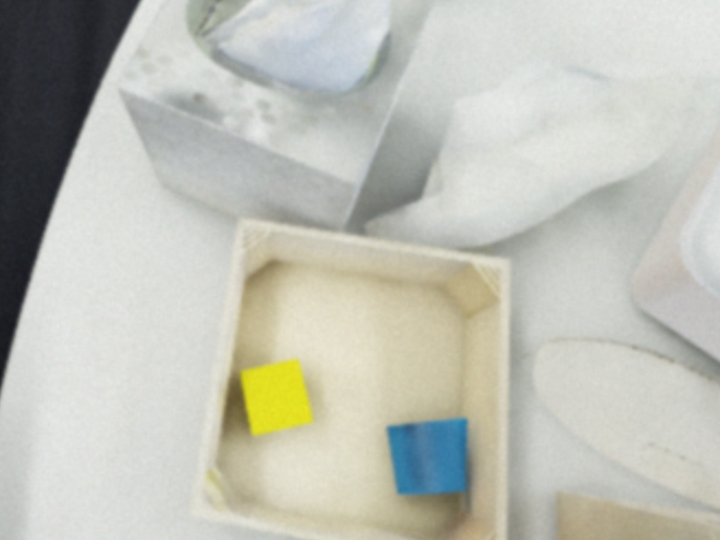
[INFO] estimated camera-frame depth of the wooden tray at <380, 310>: 0.39 m
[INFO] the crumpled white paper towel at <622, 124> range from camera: 0.36 m
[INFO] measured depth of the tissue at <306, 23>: 0.21 m
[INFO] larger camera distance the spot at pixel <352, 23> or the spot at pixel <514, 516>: the spot at pixel <514, 516>
